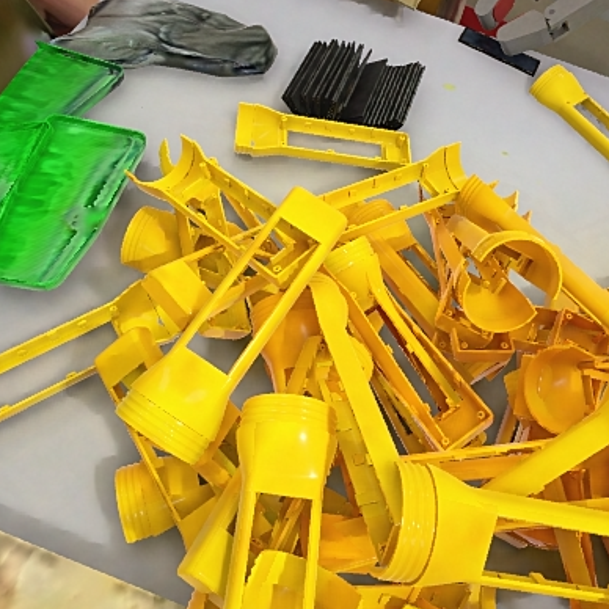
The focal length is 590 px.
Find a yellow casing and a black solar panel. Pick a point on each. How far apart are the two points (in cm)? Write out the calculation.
Yellow casing: pixel (182, 182), depth ≈ 44.1 cm
Black solar panel: pixel (521, 65), depth ≈ 66.9 cm
Difference across the image ≈ 36.7 cm
Depth difference = 66.9 - 44.1 = 22.8 cm
Total distance = √(difference across the image² + depth difference²) = √(36.7² + 22.8²) = 43.2 cm
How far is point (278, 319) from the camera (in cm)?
33.0
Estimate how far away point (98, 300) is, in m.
0.449
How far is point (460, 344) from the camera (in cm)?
41.5
